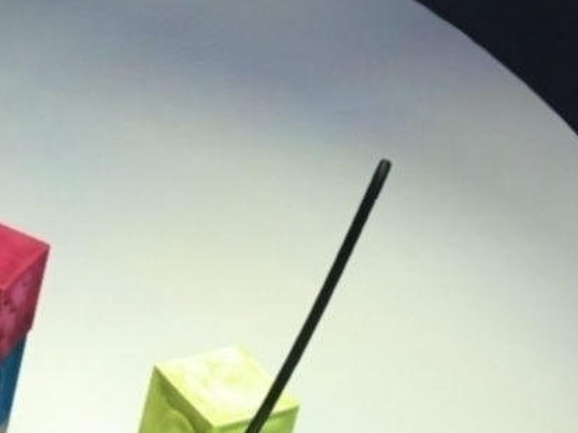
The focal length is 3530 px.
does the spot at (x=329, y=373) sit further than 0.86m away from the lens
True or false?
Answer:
True.
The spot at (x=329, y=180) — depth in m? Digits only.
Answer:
2.25
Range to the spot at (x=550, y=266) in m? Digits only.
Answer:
2.22
